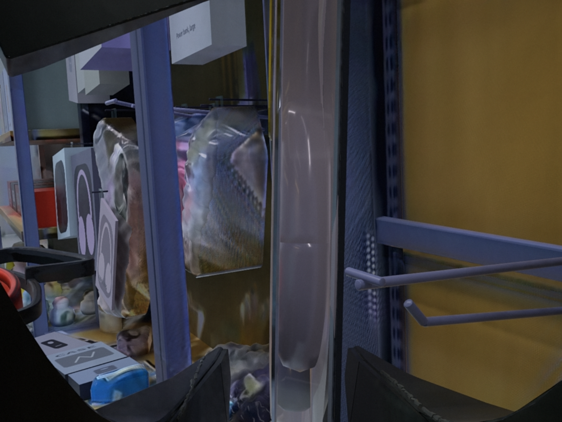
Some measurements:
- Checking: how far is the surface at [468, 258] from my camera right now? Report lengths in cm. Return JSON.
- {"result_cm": 57.0}
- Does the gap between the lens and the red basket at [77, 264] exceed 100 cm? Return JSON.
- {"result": false}
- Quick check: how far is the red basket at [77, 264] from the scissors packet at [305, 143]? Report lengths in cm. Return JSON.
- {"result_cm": 56.0}
